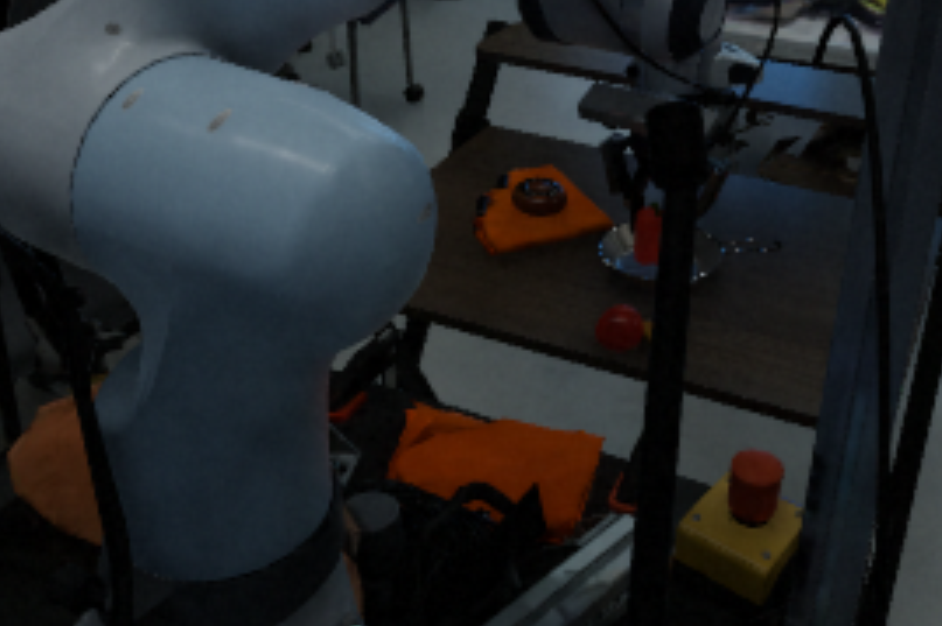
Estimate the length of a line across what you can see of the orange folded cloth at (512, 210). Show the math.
Actual size ≈ 14.1 cm
Edges: (472, 220), (584, 195)
Size in the image = √((584 − 472)² + (220 − 195)²) = 115 px
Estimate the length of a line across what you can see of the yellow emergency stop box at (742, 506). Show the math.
Actual size ≈ 11.8 cm
Edges: (725, 611), (752, 447)
Size in the image = √((752 − 725)² + (611 − 447)²) = 166 px
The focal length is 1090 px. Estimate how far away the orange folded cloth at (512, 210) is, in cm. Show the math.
Distance from the camera = focal length × actual size / size in the image = 1090 × 14.1 / 115 = 133.6 cm
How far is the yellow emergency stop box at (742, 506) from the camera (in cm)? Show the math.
Distance from the camera = focal length × actual size / size in the image = 1090 × 11.8 / 166 = 77.5 cm
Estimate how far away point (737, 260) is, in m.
1.220
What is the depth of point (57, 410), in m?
0.887
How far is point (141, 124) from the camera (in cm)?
43.4
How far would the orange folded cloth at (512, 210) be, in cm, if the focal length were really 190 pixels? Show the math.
Distance from the camera = focal length × actual size / size in the image = 190 × 14.1 / 115 = 23.3 cm
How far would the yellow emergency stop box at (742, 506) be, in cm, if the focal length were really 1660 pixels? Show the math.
Distance from the camera = focal length × actual size / size in the image = 1660 × 11.8 / 166 = 118.0 cm
